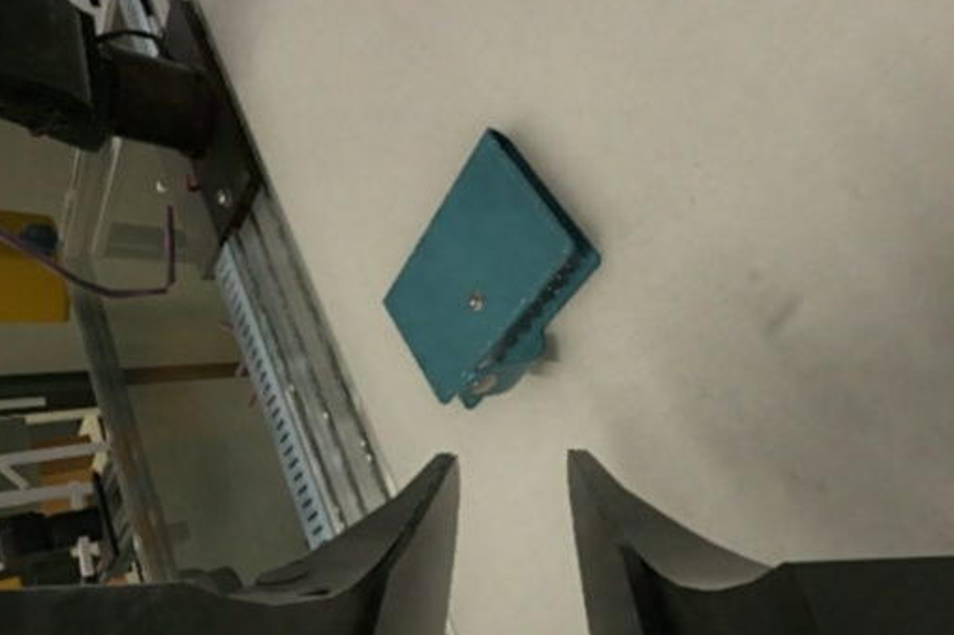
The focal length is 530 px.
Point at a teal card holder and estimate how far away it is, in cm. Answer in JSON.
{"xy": [468, 295], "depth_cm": 24.1}
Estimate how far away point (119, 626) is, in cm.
3.3
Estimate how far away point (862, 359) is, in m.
0.16
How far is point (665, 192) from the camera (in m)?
0.20
